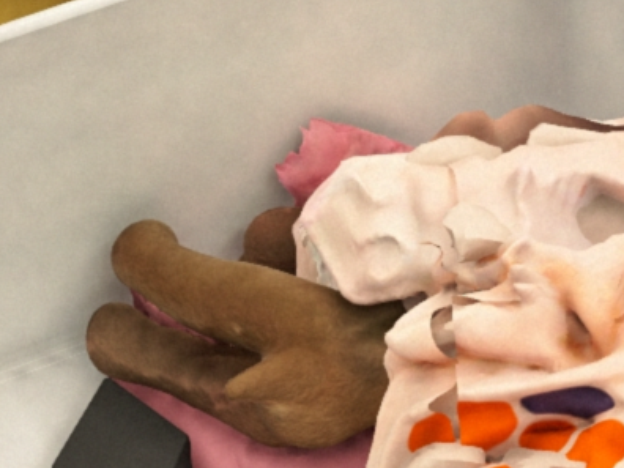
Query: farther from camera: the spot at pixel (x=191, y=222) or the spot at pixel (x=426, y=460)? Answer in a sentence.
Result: The spot at pixel (x=191, y=222) is more distant.
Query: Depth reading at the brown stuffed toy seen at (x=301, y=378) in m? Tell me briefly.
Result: 1.047 m or so.
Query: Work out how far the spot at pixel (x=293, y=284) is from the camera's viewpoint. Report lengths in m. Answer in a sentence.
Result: I'd say 1.064 m.
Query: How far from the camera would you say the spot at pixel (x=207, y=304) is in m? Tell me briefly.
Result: About 1.070 m.
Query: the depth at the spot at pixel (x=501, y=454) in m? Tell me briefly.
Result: 0.996 m or so.
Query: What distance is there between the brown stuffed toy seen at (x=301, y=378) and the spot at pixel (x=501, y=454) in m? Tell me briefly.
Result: About 0.086 m apart.
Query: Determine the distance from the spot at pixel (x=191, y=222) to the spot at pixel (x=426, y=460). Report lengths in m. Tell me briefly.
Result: Straight line: 0.198 m.
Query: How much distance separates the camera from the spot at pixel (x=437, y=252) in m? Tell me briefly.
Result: About 1.028 m from the camera.
